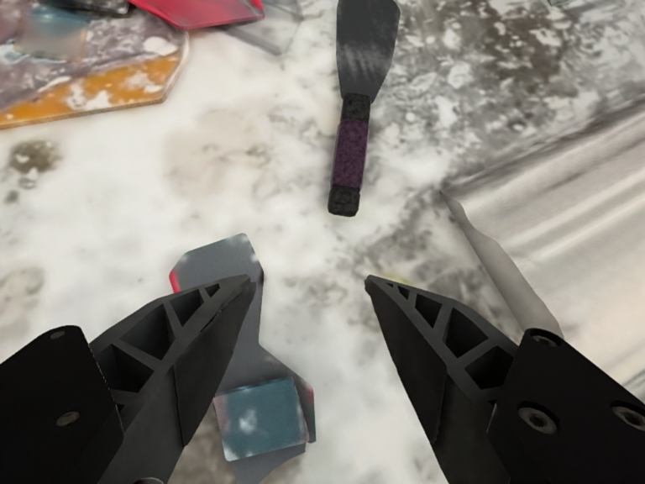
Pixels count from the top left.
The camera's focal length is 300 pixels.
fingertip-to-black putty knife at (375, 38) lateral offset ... right by 47 millimeters
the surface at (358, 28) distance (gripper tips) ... 188 millimeters
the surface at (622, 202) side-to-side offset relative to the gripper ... right by 174 millimeters
